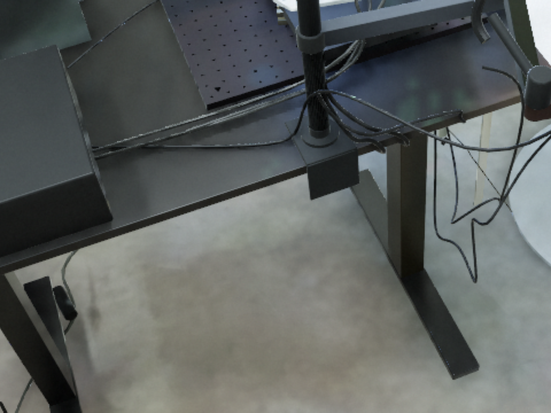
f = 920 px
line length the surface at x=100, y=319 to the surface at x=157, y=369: 21 centimeters.
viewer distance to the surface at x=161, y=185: 128 centimeters.
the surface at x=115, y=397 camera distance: 207 centimeters.
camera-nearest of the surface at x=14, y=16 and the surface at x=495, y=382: The surface at x=14, y=16.
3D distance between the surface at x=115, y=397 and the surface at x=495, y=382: 84 centimeters.
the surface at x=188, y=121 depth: 131 centimeters.
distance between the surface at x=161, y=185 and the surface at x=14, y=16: 39 centimeters.
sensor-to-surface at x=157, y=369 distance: 210 centimeters.
